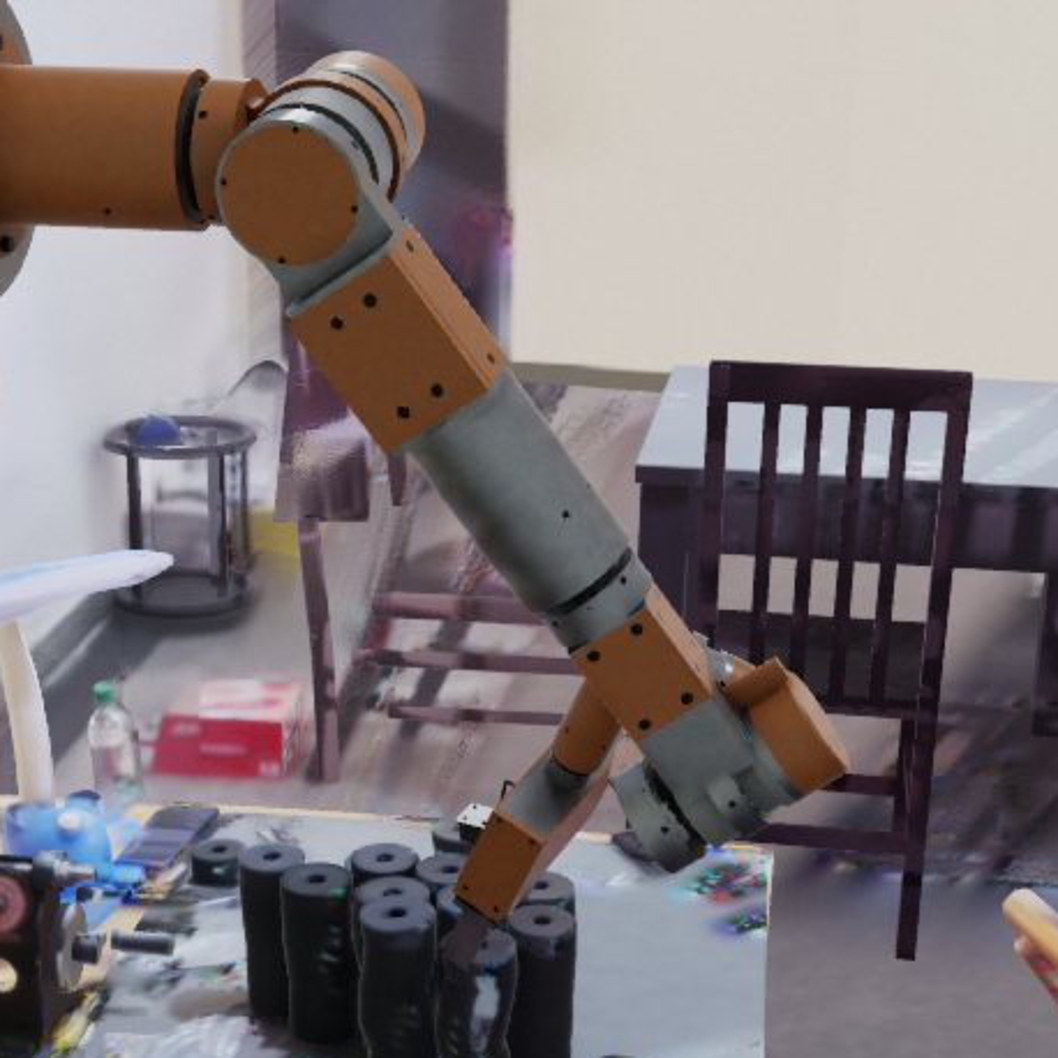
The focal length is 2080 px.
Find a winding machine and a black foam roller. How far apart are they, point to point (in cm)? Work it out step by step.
Winding machine: at (15, 925), depth ≈ 177.2 cm
Black foam roller: at (317, 1017), depth ≈ 178.9 cm
Difference across the image ≈ 27.0 cm
Depth difference = 178.9 − 177.2 = 1.7 cm
Straight-line distance = √(difference across the image² + depth difference²) = √(27.0² + 1.7²) = 27.1 cm
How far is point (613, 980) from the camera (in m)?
1.910
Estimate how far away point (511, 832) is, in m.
1.452
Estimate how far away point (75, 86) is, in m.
1.049
